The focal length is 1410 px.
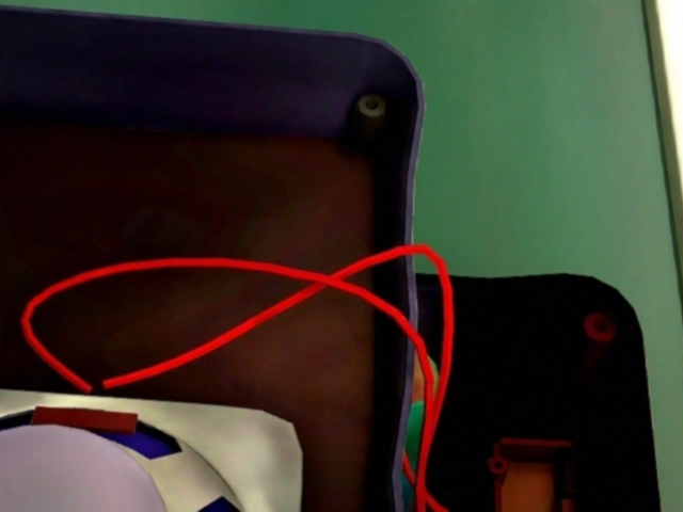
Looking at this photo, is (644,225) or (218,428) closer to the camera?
(218,428)

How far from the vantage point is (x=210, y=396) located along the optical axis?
326 mm

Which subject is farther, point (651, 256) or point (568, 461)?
point (651, 256)

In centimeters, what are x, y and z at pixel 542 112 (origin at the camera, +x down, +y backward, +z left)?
(-5.2, -50.5, -7.2)

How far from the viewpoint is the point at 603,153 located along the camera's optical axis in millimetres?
497

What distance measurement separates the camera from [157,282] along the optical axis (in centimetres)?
34.2

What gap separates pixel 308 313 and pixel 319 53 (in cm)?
6.9

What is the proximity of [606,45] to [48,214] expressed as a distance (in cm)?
25.2

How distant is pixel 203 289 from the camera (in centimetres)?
34.2

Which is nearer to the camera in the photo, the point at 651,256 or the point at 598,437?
the point at 598,437

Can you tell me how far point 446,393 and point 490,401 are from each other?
13 mm

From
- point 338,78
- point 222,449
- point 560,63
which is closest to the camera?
point 222,449

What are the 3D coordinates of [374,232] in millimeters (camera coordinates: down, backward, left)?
(-6, -357, -8)

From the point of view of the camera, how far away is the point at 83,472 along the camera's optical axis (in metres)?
0.27

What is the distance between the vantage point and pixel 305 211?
0.36 metres

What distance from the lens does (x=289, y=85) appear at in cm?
37.3

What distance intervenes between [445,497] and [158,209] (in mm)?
128

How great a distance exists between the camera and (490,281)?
1.189 ft

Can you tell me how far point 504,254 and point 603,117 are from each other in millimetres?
72

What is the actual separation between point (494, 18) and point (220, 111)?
0.601ft

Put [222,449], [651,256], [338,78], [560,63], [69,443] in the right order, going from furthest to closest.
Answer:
[560,63]
[651,256]
[338,78]
[222,449]
[69,443]

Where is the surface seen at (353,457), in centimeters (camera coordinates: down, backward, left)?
(4.6, -32.0, -0.3)

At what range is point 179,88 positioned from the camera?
1.228ft
